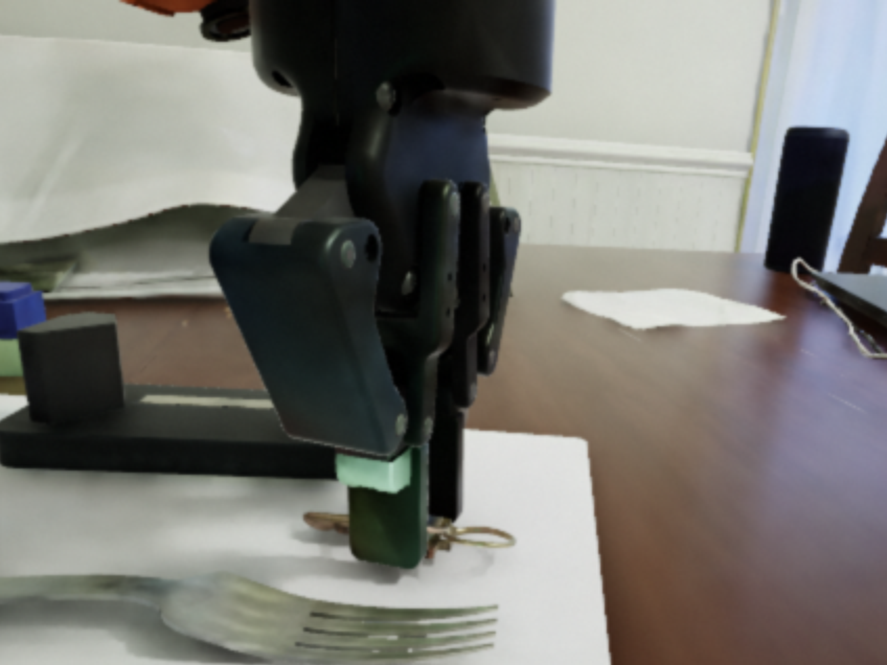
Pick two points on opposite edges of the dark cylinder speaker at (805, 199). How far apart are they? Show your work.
Physical size ~ 7.6 cm
Opposite edges: (774, 194), (836, 204)
Size in pixels = sqrt((836 - 774)**2 + (204 - 194)**2) = 63 px
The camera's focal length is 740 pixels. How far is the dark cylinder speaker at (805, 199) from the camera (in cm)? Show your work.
Distance from the camera = focal length * physical size / size in pixels = 740 * 7.6 / 63 = 89.3 cm
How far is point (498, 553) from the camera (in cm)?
23.3
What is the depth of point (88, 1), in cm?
137.4
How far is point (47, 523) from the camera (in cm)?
23.2
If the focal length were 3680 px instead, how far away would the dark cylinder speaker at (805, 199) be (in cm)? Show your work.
Distance from the camera = focal length * physical size / size in pixels = 3680 * 7.6 / 63 = 443.9 cm
